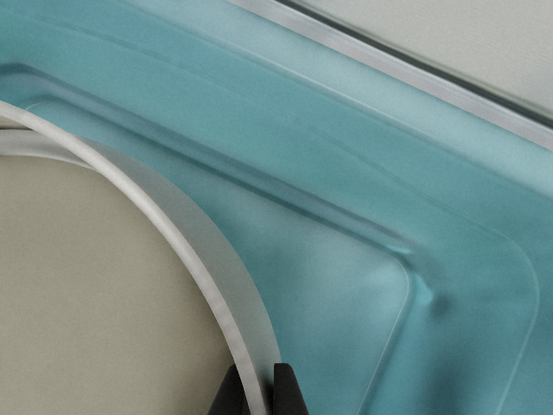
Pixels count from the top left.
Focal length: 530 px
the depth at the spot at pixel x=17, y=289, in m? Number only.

0.136

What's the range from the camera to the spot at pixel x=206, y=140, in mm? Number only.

264

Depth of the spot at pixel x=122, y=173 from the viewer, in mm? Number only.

90

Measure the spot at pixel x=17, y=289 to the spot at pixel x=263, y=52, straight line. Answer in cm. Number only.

9.4

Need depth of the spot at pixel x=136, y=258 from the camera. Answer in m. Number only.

0.131

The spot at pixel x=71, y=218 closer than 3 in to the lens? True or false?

False

